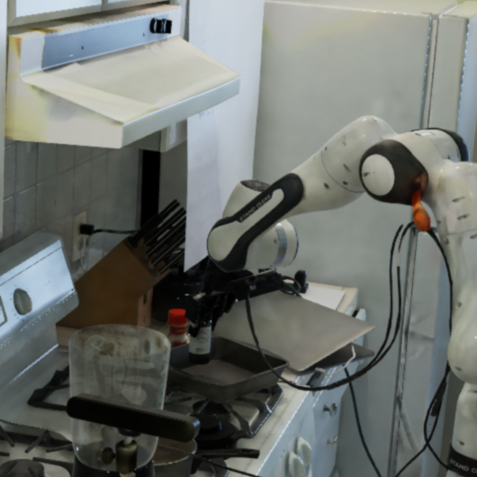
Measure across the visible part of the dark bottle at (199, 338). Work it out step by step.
Actual size ≈ 8.2 cm
Edge pixels: (198, 364), (200, 325)
Size in the image = √((200 − 198)² + (364 − 325)²) = 39 px
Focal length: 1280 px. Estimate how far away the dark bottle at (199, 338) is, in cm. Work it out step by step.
Distance = focal length × actual size ÷ size in the image = 1280 × 8.2 ÷ 39 = 269.1 cm
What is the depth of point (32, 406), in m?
2.51
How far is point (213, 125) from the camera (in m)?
2.87
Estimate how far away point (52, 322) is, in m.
2.62
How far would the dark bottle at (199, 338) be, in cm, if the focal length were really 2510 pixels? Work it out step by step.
Distance = focal length × actual size ÷ size in the image = 2510 × 8.2 ÷ 39 = 527.7 cm
